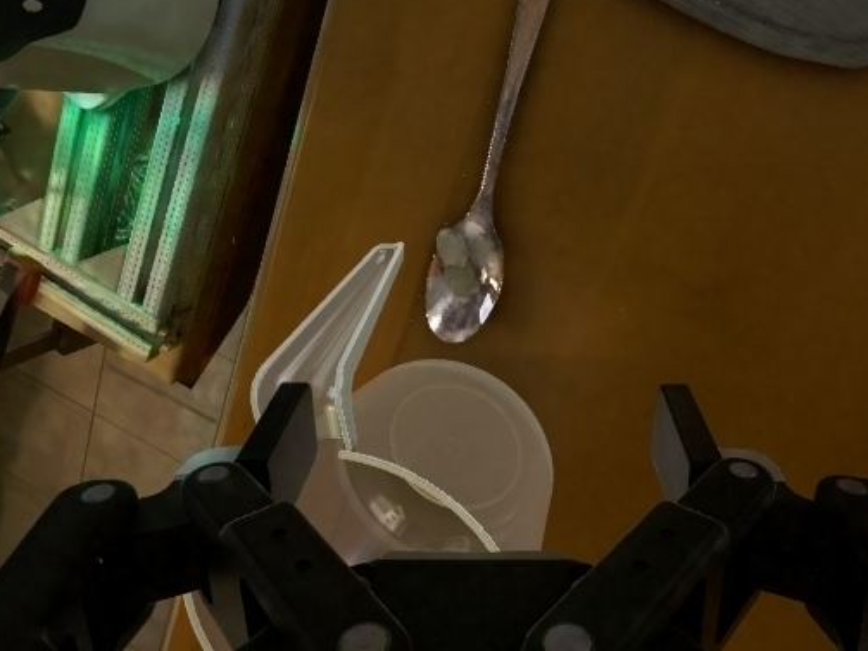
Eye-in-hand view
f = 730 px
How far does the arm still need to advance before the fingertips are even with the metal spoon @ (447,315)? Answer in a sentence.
Along where the gripper points, the separation between its tips and the metal spoon @ (447,315) is 0.138 meters.
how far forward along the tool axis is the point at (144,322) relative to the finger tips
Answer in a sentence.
The approach depth from the fingertips to the point at (144,322) is about 0.311 meters.
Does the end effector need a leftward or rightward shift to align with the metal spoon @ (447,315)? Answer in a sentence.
With respect to the fingers, the metal spoon @ (447,315) is located on the left.
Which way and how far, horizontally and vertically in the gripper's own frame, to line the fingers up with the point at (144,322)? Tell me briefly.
Move the gripper 0.255 meters left and 0.106 meters down.
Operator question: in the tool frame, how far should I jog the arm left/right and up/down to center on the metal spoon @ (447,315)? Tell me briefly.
Move 0.021 meters left and 0.032 meters down.
